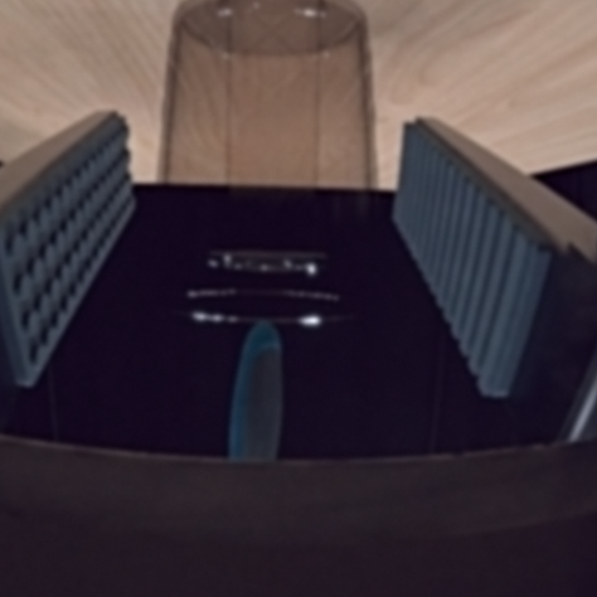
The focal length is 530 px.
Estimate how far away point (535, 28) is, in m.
0.165
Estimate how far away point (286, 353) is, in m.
1.741
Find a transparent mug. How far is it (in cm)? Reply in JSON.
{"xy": [256, 132], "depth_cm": 11.6}
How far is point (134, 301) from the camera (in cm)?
185.5
